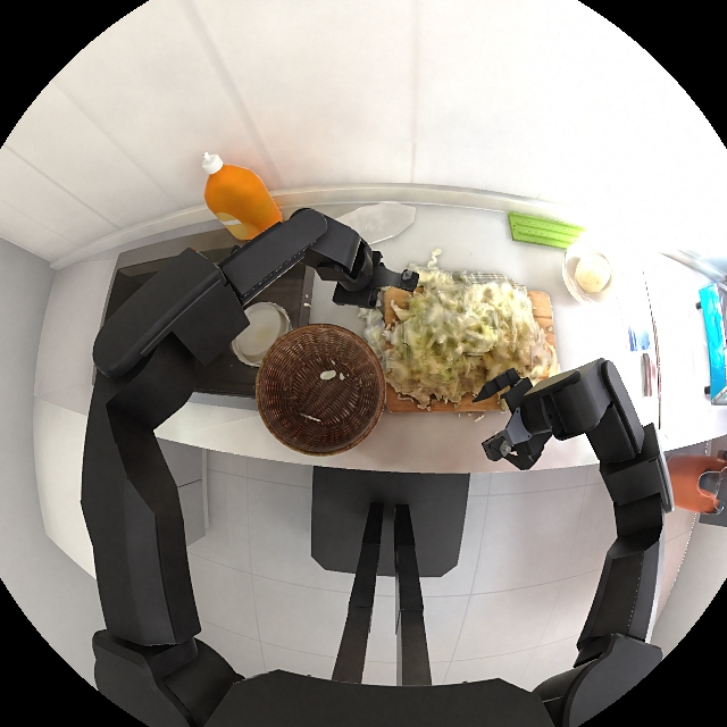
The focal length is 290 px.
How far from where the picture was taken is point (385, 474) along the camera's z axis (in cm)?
103.3

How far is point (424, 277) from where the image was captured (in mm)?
532

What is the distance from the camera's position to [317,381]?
1.805 feet

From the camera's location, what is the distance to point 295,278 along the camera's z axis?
0.801 m

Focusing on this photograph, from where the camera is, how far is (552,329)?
1.662 ft

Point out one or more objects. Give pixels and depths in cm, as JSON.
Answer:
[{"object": "brown woven basket", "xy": [286, 392], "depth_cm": 54.8}, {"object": "orange soap bottle", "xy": [226, 201], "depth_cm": 46.8}, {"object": "wooden cutting board", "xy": [392, 400], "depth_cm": 52.2}, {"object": "flat green slab", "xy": [552, 232], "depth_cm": 54.5}]

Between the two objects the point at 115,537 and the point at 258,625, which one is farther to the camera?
the point at 258,625

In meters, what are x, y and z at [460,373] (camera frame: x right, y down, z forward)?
(0.168, 0.017, 0.484)

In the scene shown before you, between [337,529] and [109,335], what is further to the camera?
[337,529]

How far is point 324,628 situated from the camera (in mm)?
1159

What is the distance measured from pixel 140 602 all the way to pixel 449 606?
1.623 m

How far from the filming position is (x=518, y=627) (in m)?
1.042

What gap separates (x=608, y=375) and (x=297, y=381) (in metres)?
0.520

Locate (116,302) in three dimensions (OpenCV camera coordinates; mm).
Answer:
(-806, -198, 693)

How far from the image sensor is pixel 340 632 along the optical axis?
3.767 ft

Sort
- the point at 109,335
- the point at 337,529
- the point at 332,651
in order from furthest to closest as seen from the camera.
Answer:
the point at 332,651 → the point at 337,529 → the point at 109,335

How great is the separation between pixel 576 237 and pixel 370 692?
2.906ft

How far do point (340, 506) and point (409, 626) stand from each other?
0.715m
